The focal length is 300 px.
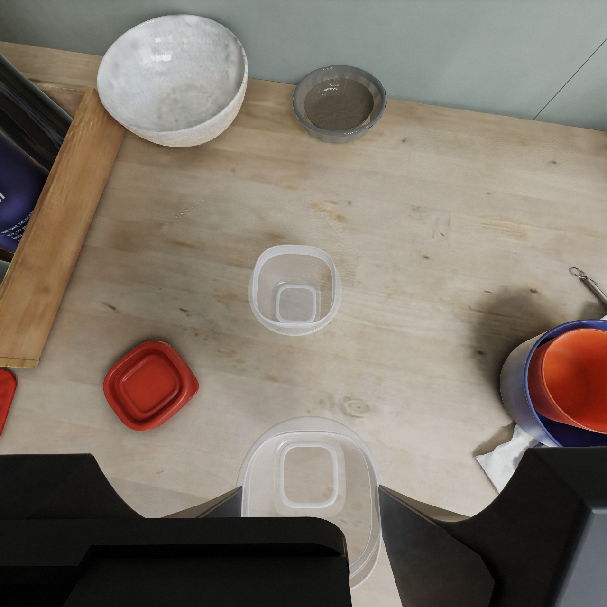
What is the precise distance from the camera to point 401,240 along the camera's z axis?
0.985 feet

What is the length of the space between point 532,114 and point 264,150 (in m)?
0.32

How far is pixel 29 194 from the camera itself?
0.24 meters

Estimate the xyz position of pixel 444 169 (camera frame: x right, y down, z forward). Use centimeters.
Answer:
(15.3, -14.5, 32.2)

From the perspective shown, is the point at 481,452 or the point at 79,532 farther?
the point at 481,452

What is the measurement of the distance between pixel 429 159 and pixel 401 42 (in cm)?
11.4

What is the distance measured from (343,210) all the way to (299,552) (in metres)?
0.30

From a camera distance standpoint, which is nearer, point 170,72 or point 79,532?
point 79,532

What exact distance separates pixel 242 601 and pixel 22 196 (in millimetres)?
327

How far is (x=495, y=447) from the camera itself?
252 millimetres

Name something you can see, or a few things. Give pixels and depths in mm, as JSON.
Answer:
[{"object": "white bowl", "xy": [197, 80], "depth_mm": 337}, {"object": "small round dish", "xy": [319, 91], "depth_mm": 332}, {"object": "red lid", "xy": [135, 390], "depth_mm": 258}, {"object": "clear lunchbox", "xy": [297, 296], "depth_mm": 283}]

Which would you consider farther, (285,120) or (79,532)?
(285,120)

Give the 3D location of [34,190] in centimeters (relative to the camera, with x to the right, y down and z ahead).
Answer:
(-22.6, -9.5, 24.9)

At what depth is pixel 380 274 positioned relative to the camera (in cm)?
29.1

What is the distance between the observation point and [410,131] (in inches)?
13.15

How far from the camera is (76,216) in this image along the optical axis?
0.28 metres

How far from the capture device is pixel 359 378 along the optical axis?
26.6cm

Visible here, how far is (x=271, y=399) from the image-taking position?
26.1 centimetres
